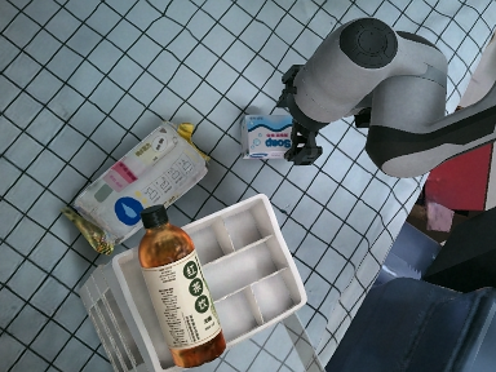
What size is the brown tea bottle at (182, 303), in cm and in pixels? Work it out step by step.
True size ≈ 17.1 cm
Edges: (157, 226), (203, 364)
Apparent size = sqrt((203 - 157)^2 + (364 - 226)^2) = 145 px
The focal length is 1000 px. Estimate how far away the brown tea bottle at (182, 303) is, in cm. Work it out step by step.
Depth = focal length * true size / apparent size = 1000 * 17.1 / 145 = 117.9 cm
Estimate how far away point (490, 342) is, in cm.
156.6
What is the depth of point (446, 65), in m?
1.30
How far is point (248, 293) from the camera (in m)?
1.26
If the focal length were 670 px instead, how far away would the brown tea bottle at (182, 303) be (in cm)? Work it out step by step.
Depth = focal length * true size / apparent size = 670 * 17.1 / 145 = 79.0 cm
